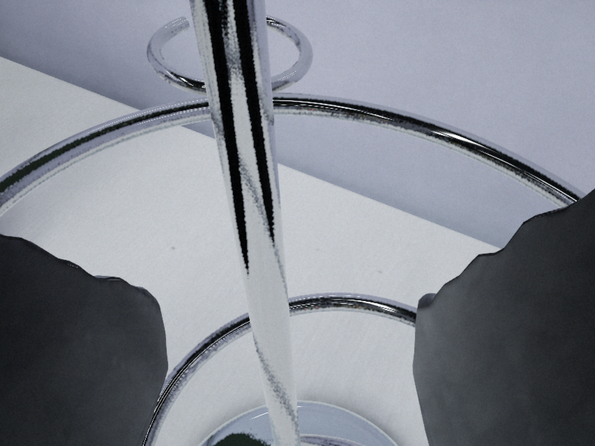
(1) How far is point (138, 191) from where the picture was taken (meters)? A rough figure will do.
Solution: Its depth is about 0.46 meters.
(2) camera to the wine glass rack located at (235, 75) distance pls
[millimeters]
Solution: Roughly 43 millimeters.
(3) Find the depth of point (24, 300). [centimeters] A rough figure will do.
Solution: Depth: 4 centimeters.
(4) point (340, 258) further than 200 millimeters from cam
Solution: Yes.
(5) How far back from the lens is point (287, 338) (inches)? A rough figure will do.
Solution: Depth: 3 inches.
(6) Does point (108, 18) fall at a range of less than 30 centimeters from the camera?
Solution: No.
